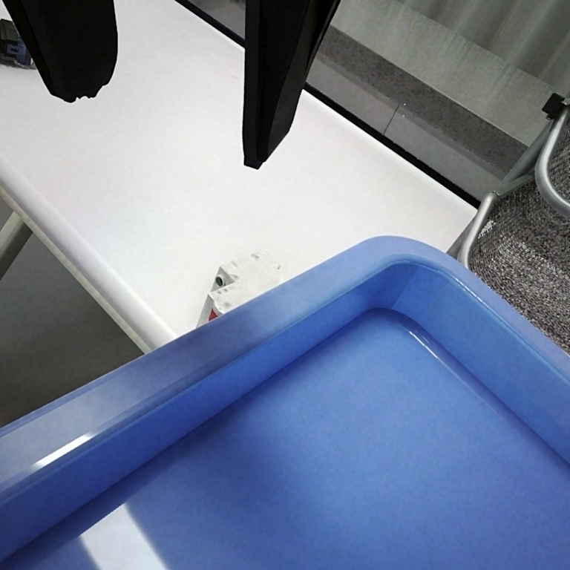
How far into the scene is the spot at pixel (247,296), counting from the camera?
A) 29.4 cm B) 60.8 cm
A
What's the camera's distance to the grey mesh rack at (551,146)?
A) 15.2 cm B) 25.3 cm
B
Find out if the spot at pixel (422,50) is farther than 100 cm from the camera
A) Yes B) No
B
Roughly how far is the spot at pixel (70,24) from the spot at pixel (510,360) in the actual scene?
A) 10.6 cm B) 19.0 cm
B
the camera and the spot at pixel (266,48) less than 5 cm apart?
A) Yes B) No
B
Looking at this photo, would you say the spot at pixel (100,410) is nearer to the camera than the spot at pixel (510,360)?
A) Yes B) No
A
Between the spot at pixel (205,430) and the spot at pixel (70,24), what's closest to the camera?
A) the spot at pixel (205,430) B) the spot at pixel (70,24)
B
